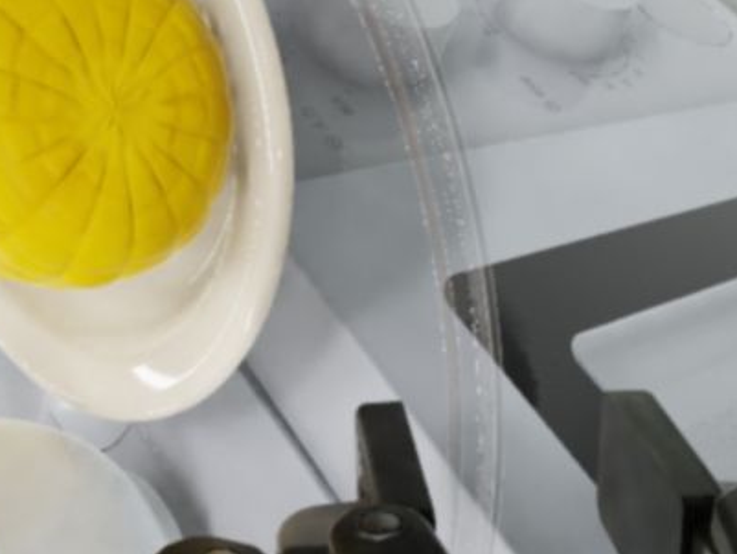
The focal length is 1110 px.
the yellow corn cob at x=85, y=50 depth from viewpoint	6in.
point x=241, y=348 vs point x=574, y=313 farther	Point x=574, y=313.
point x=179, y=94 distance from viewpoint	7in.
